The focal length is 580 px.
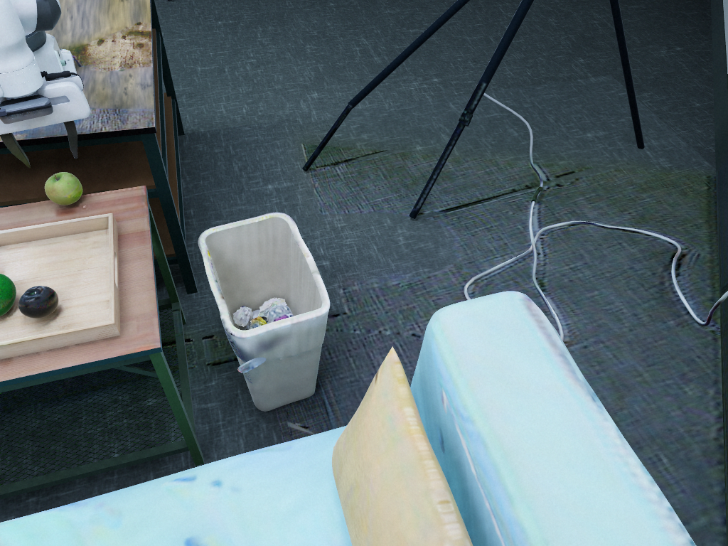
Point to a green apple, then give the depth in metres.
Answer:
[56, 188], 1.185 metres

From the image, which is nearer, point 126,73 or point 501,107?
point 126,73

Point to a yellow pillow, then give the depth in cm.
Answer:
(402, 507), 64.9 cm

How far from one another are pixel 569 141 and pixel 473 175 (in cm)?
47.5

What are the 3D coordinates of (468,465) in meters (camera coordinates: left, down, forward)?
(-0.132, 0.243, 0.731)

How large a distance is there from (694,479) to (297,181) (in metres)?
1.483

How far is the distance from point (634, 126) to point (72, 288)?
2014 millimetres

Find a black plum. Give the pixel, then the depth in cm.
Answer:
(43, 307), 99.1 cm

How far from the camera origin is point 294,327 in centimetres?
118.0

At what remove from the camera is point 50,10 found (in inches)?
40.87

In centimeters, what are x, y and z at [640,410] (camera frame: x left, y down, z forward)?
(-71.8, 35.8, 150.4)

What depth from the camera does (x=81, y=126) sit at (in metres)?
1.272

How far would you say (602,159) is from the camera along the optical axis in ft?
7.310

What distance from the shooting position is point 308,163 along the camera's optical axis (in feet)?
6.810

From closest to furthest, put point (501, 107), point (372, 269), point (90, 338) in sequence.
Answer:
1. point (90, 338)
2. point (372, 269)
3. point (501, 107)

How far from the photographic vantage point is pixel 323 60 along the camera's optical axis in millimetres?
2653

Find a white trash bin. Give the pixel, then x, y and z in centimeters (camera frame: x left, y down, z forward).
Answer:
(267, 253), at (23.9, -4.8, 143.5)

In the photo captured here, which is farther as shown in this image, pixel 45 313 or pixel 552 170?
pixel 552 170

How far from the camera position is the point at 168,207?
4.782ft

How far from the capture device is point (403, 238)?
189.6 cm

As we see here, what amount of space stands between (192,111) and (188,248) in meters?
0.783
